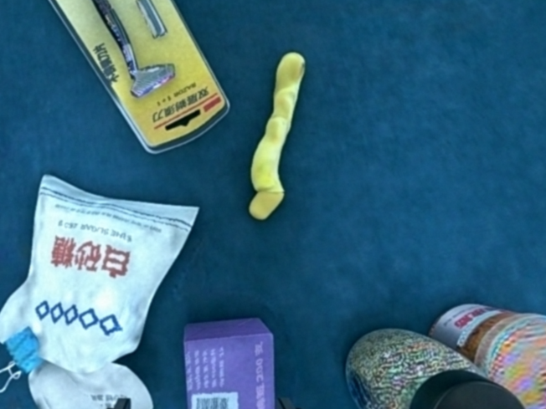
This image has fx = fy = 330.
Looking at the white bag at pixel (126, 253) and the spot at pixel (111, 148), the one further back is the spot at pixel (111, 148).
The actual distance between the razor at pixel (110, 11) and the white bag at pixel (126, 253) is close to 20.9 centimeters.
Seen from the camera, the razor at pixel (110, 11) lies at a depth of 26.3 centimeters.
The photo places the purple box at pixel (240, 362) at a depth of 24.7 centimeters.
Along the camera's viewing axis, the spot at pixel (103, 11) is 26.2 centimeters out.
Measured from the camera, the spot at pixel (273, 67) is 32.5 centimeters away.
